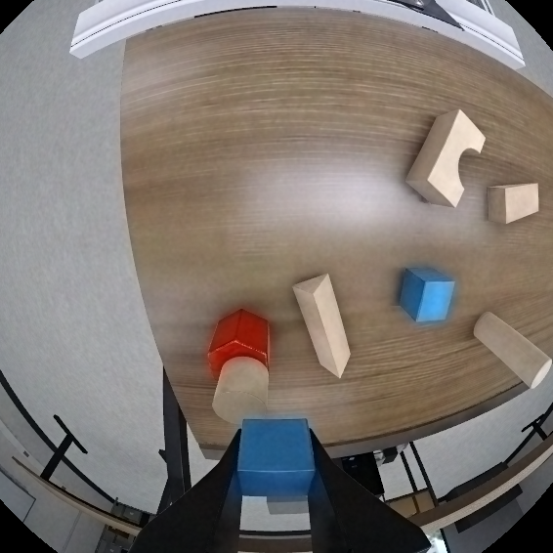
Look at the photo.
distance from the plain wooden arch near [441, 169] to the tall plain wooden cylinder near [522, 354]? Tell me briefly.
Close to 164 millimeters.
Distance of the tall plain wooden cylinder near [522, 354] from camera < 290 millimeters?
yes
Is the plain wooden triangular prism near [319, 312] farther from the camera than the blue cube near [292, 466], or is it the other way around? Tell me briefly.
I'd go with the plain wooden triangular prism.
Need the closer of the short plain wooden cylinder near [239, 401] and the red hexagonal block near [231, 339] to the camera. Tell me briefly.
The short plain wooden cylinder is the nearer one.
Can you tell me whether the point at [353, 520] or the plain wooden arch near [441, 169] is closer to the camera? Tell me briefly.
It's the point at [353, 520].
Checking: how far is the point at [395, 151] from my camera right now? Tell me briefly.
137 millimeters, roughly.
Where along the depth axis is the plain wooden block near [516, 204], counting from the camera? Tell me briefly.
130 millimeters or so.
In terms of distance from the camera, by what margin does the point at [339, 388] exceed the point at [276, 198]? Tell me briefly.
I'd say 56 millimeters.
